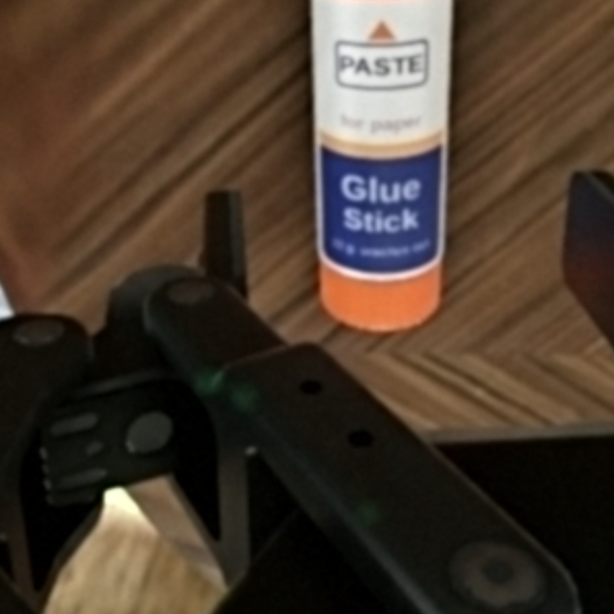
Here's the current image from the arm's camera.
What is the distance between the spot at pixel column 483, row 378 and the glue stick at column 371, row 116, measured point to point?
[A] 2.2 inches
[B] 10.4 inches
[C] 3.7 inches
[D] 6.2 inches
C
From this vantage point, how far off is the glue stick at column 371, row 116?
[A] 6.9 inches
[B] 10.7 inches
[C] 2.9 inches
[D] 4.5 inches
A
Depth reading at the spot at pixel column 483, row 378?
[A] 4.5 inches
[B] 9.7 inches
[C] 2.1 inches
[D] 20.7 inches
B
I'd like the distance from the camera to the spot at pixel column 450, row 244.
[A] 39.2 inches
[B] 8.8 inches
[C] 18.6 inches
[D] 4.2 inches
B
Figure out whether the spot at pixel column 54, row 452 or the spot at pixel column 273, row 402 is nearer the camera.
[A] the spot at pixel column 54, row 452
[B] the spot at pixel column 273, row 402
B
Checking: how far is the spot at pixel column 260, row 132 from my camera right now?
[A] 4.2 inches
[B] 8.0 inches
B
Pick the farther one: the spot at pixel column 345, row 398 or the spot at pixel column 33, row 85.
[A] the spot at pixel column 345, row 398
[B] the spot at pixel column 33, row 85
B
The spot at pixel column 345, row 398 is how far from the spot at pixel column 33, row 85?
[A] 3.0 inches
[B] 5.1 inches
[C] 1.0 inches
[D] 1.8 inches
B
